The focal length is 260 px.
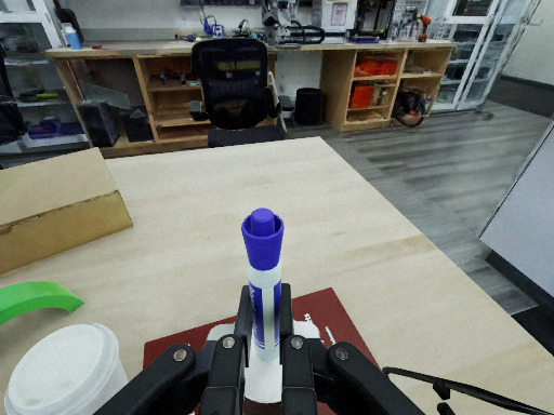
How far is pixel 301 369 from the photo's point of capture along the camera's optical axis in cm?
10.2

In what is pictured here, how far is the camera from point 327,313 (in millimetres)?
333

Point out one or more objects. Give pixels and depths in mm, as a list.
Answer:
- green arch (20, 297): 315 mm
- brown cardboard box (55, 224): 425 mm

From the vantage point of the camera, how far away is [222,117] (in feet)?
5.79

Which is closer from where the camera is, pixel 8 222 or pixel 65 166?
pixel 8 222

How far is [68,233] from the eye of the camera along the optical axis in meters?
0.45

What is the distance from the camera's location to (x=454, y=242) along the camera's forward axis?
172.7 cm

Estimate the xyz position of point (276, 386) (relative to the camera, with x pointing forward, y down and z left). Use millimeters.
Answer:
(181, 123, 0)

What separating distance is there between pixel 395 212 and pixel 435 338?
27.1 centimetres

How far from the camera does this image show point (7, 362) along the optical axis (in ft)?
1.04

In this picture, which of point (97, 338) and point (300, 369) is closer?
point (300, 369)

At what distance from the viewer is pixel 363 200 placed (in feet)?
1.95

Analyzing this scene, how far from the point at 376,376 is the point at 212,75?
5.869 ft

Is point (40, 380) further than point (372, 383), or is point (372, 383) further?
point (40, 380)

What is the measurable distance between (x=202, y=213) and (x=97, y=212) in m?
0.18

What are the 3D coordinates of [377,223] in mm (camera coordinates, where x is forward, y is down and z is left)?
(532, 32, -202)

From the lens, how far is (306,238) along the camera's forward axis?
495mm

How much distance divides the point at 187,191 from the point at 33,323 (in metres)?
0.34
